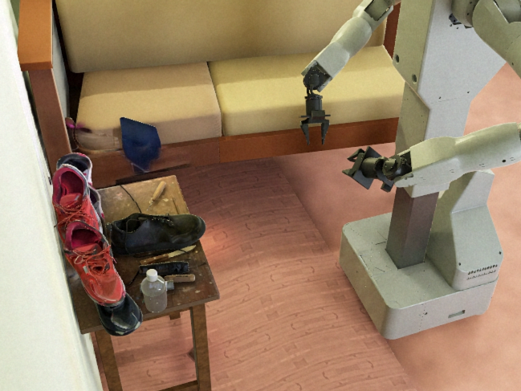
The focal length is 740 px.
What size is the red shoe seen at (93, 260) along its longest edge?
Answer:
28 cm
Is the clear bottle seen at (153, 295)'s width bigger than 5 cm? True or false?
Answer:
true
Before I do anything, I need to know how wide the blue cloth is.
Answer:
15 cm
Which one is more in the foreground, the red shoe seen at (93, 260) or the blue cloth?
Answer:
the red shoe
